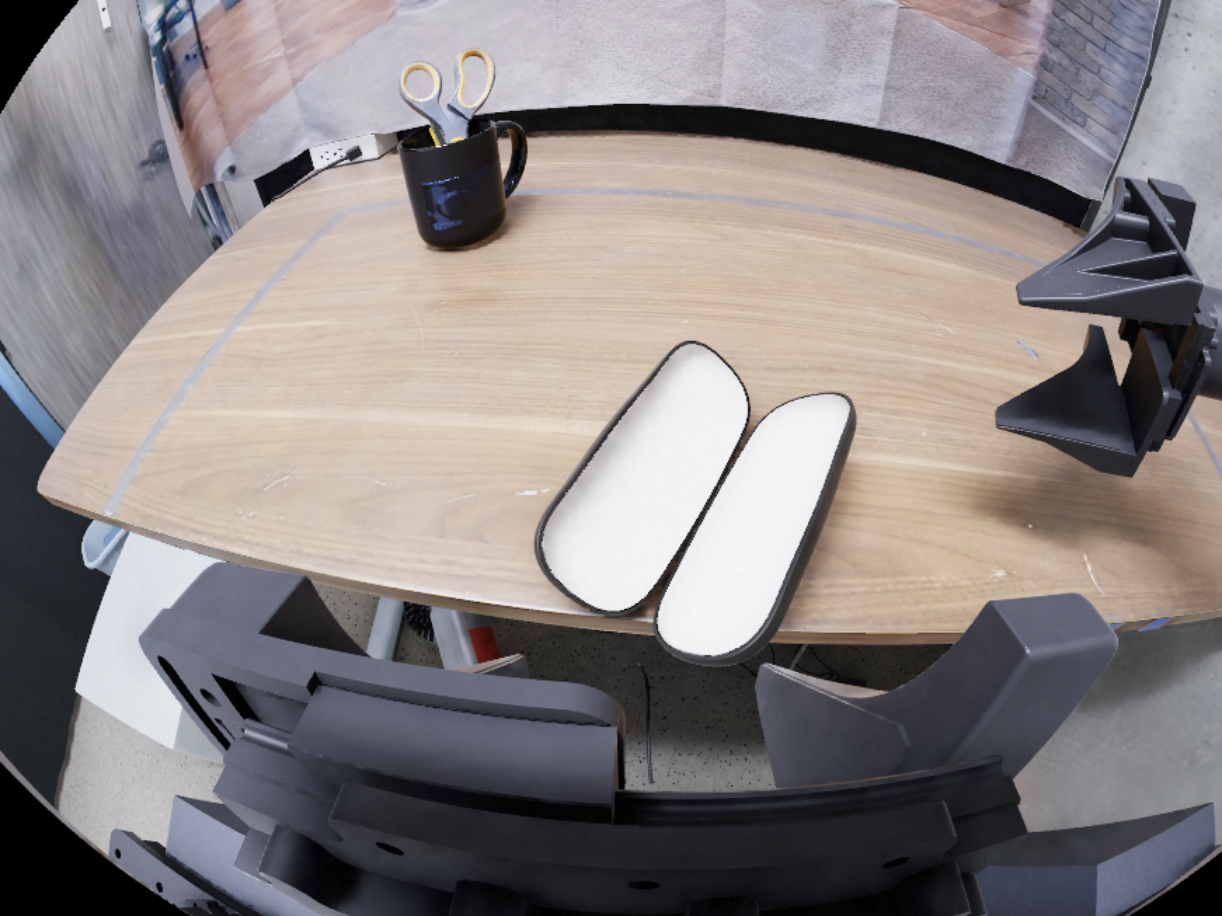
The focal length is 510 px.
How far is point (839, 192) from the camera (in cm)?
54.4
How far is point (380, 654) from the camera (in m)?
1.01
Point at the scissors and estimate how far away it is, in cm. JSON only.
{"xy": [456, 119], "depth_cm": 37.2}
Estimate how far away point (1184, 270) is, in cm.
10.6
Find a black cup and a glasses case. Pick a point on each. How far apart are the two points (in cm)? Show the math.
Black cup: pixel (472, 206), depth ≈ 39.4 cm
Glasses case: pixel (702, 403), depth ≈ 29.2 cm
Offset across the image ≈ 27.4 cm
Depth offset = 39.4 − 29.2 = 10.2 cm
Straight-line distance = √(offset across the image² + depth offset²) = √(27.4² + 10.2²) = 29.2 cm
